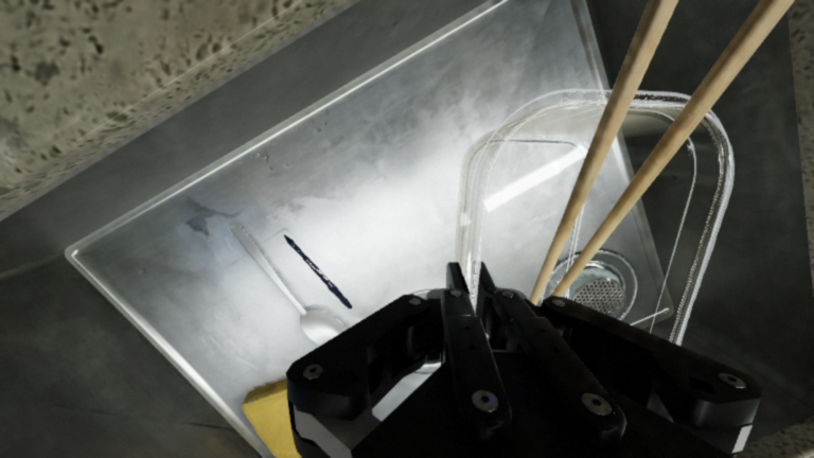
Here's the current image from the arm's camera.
Prompt: How far should the hand move laterally to line up with the spoon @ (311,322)? Use m.
Response: left 0.143

Prompt: how much further does the gripper need to advance to be level with the spoon
Use m.
Response: 0.135

